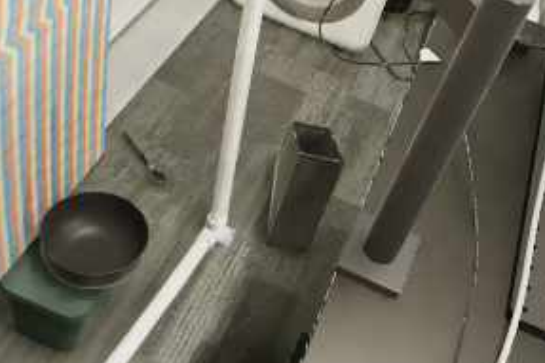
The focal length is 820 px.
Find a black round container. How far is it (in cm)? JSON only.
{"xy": [101, 246], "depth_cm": 149.9}
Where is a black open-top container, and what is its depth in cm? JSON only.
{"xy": [318, 171], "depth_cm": 165.8}
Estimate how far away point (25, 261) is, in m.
1.433
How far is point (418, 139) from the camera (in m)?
0.612
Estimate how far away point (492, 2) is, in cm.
52.4
